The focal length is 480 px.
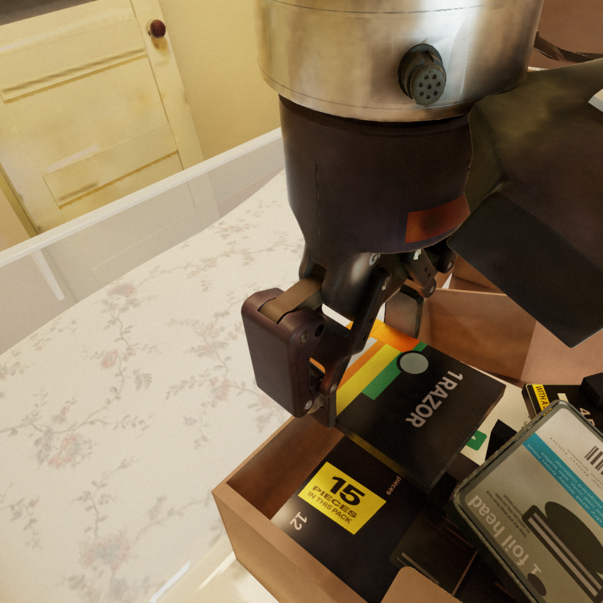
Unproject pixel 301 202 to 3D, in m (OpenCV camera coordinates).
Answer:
(0.000, -0.037, 0.179)

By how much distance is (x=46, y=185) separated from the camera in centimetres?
148.8

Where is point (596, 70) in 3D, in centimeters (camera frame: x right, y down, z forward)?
(9.1, -7.1, 14.6)

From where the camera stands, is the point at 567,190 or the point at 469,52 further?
the point at 469,52

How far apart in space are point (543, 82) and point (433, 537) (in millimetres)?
246

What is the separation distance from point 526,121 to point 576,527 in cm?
22.4

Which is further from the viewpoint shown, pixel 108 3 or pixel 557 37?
pixel 108 3

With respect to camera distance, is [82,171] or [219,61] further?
[219,61]

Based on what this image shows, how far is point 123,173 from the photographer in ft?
5.447

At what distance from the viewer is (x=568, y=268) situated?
0.309 ft

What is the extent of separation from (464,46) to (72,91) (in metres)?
1.631

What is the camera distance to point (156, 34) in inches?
59.23

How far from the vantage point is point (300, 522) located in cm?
28.6

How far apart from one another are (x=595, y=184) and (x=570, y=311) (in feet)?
0.097

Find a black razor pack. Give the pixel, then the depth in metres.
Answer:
(397, 383), 0.270 metres

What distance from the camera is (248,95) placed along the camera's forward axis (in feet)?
6.568

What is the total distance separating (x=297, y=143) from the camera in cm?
16.2

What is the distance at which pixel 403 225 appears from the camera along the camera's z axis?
0.165m
